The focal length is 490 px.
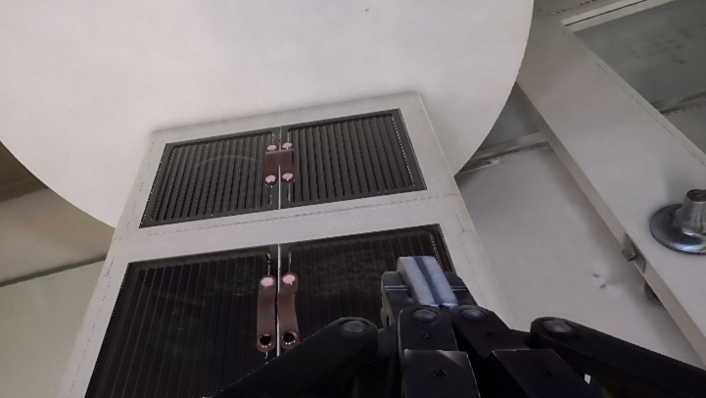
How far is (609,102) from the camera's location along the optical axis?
0.973 metres

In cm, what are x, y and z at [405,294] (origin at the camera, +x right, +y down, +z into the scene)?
(1.5, 2.8, 14.3)

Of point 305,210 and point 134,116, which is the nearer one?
point 305,210

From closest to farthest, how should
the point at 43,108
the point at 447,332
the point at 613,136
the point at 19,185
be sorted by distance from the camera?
1. the point at 447,332
2. the point at 43,108
3. the point at 613,136
4. the point at 19,185

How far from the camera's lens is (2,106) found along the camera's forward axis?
0.761m

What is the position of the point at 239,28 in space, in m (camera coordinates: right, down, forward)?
(-0.175, -0.259, 0.731)

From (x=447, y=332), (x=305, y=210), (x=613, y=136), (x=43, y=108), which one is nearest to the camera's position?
(x=447, y=332)

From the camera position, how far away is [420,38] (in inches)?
30.66

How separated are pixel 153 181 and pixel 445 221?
0.432 meters

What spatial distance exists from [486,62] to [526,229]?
34.3 cm

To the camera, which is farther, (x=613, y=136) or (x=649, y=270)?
(x=613, y=136)

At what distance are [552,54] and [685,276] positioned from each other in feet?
2.027

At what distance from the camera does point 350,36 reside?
0.762 metres

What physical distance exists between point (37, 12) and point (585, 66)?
1023 millimetres

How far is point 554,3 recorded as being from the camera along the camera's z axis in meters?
1.299

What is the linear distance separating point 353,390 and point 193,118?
30.80 inches

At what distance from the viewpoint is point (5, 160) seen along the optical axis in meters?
1.647

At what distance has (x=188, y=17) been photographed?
70.9cm

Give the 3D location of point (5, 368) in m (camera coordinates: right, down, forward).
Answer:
(-0.803, 0.391, 1.035)

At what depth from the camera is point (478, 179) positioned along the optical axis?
1.110 metres

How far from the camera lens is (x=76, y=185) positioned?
34.76 inches

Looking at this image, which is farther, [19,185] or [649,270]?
[19,185]

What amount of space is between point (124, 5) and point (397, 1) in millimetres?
402
